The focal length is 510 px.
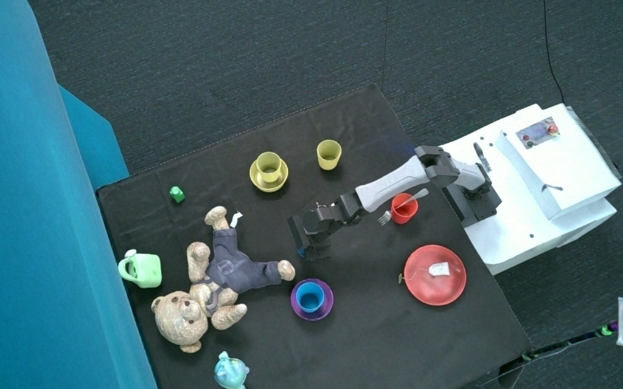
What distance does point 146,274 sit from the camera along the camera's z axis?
142.9 centimetres

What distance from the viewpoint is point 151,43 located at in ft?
8.440

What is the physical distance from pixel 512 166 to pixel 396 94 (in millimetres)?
807

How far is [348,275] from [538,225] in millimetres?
721

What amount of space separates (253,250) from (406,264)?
458mm

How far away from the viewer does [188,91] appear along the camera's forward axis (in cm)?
245.8

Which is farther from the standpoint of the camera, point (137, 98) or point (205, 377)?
point (137, 98)

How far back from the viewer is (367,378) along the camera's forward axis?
1406 millimetres

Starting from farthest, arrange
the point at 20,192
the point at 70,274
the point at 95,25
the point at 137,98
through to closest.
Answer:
1. the point at 95,25
2. the point at 137,98
3. the point at 70,274
4. the point at 20,192

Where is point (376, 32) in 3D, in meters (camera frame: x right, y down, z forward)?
(0.336, -0.832, 2.638)

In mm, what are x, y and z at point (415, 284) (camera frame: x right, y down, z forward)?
(306, 265, 1515)

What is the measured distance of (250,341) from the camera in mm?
1440

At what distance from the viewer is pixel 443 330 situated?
1465mm

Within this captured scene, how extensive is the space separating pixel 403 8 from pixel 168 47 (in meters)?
1.233

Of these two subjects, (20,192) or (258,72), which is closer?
(20,192)

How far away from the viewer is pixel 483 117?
2.438 m

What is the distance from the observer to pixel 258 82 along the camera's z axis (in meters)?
2.490
